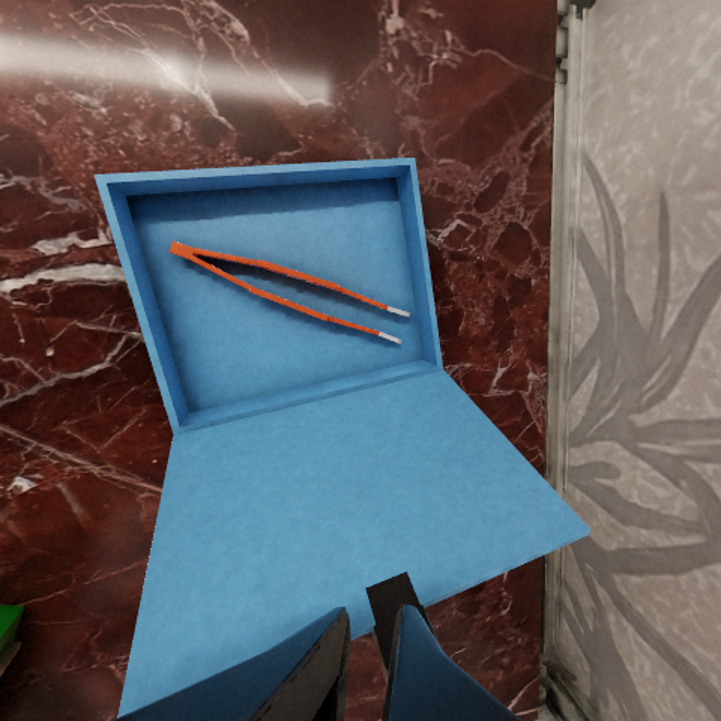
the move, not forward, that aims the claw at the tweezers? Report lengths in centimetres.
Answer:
11.9 cm to the left / 12.3 cm up
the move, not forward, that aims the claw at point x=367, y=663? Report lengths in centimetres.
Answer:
3.0 cm to the left / 18.8 cm down
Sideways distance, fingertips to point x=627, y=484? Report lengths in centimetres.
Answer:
20.5 cm to the right
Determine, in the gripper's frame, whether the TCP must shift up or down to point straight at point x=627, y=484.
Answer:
down
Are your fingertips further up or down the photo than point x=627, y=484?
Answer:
down
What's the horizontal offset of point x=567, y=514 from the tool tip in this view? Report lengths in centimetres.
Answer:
7.4 cm to the right
